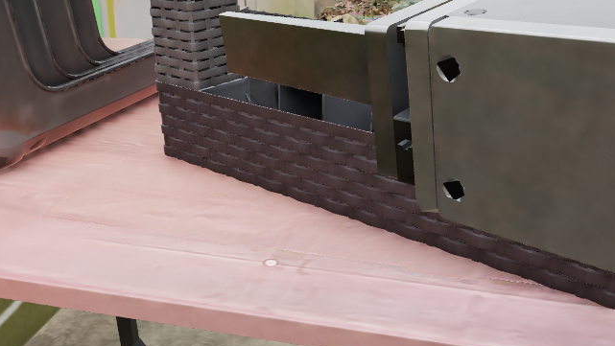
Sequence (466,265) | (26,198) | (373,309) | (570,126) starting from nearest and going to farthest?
(570,126) < (373,309) < (466,265) < (26,198)

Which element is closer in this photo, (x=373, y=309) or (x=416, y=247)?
(x=373, y=309)

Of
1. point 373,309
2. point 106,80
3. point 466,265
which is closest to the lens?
point 373,309

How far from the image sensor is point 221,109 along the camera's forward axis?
1.913ft

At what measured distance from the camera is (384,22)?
0.14 meters

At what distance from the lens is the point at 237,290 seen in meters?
0.43

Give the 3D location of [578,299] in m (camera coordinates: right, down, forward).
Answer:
(0.169, 0.079, 0.408)

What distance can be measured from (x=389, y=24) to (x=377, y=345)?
0.925 feet

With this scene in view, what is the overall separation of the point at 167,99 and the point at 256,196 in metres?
0.14

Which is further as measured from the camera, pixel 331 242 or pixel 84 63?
pixel 84 63

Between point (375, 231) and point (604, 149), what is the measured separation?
393mm

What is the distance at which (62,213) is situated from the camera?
1.804 ft

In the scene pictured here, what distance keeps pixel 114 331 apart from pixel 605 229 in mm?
1668

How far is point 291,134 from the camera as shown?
0.53m

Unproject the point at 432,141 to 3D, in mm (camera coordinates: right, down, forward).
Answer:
(26, -7, 136)

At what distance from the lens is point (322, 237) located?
0.49 meters

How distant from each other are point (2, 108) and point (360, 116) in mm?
332

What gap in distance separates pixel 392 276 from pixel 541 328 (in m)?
0.10

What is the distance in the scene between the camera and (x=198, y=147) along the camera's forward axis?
624 mm

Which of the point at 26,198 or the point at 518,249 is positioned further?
the point at 26,198

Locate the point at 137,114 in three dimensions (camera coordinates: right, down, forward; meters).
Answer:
(-0.207, -0.071, 0.802)

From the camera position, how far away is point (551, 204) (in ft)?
0.40

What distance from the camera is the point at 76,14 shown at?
0.71m
